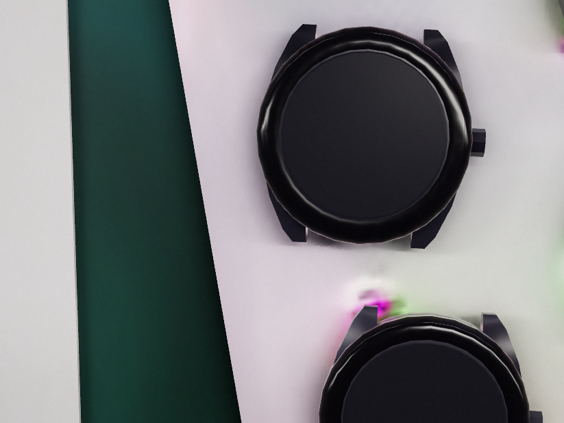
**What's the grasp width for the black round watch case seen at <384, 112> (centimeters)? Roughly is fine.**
4 cm

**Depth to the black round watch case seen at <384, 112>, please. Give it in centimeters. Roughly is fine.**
18 cm

